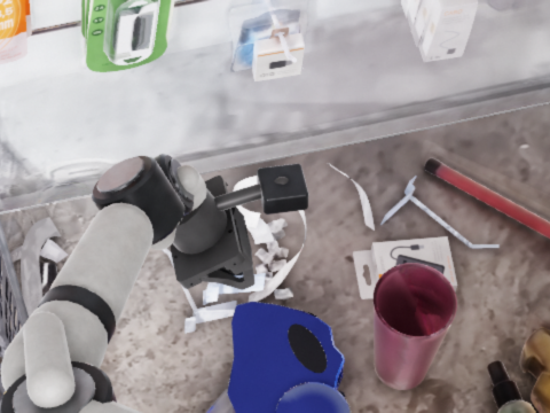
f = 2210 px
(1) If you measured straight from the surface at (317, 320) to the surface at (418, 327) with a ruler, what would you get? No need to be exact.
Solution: ~0.1 m.
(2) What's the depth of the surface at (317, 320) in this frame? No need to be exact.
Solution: ~2.2 m.
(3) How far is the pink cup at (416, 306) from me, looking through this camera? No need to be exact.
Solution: ~2.2 m.
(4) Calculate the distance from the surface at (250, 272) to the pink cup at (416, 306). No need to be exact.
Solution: ~0.2 m.
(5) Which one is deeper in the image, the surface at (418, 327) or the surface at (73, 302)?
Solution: The surface at (418, 327).
